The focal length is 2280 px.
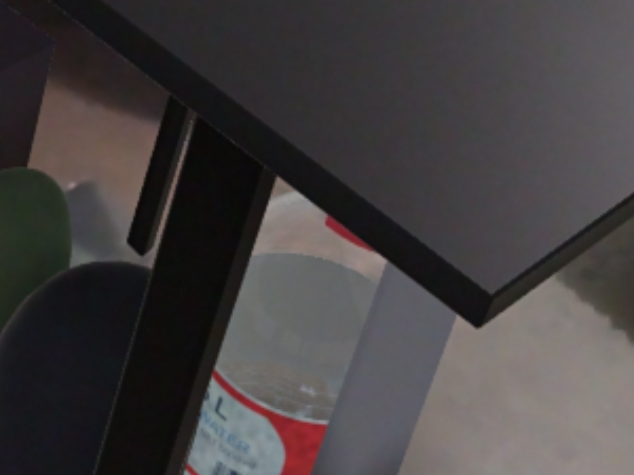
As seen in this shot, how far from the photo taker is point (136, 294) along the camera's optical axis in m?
1.261

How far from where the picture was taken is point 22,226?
1.292 m

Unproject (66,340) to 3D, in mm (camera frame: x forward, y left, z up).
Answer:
(1234, 136, -56)

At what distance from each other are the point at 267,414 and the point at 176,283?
52.7 centimetres

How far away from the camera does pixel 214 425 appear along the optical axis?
63.16 inches

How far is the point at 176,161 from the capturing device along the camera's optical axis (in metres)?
1.869

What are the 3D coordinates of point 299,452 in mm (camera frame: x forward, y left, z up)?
(1589, 12, -150)

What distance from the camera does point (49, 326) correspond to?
124.1 centimetres

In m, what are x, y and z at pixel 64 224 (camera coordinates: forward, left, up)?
(1.321, 0.147, 0.007)

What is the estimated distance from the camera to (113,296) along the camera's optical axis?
4.117 ft

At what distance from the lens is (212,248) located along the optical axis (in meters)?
1.028

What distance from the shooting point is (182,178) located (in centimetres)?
102.2

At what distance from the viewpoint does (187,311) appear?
1.057 metres
